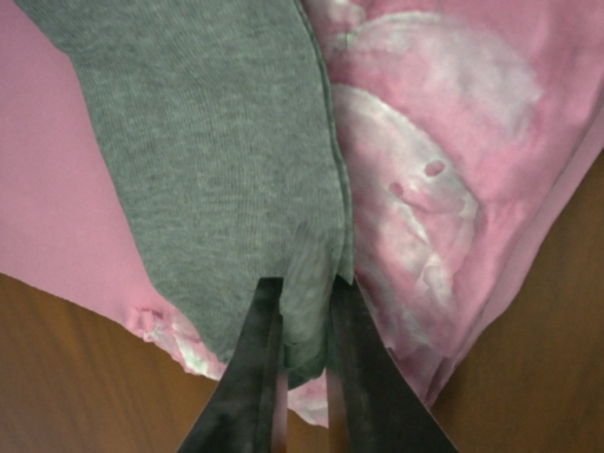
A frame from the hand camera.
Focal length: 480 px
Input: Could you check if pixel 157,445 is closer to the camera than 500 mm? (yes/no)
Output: yes
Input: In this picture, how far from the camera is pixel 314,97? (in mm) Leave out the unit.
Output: 91
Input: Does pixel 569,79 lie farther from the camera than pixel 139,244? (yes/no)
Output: no
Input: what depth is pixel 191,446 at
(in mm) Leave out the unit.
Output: 70
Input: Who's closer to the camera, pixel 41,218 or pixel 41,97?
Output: pixel 41,97
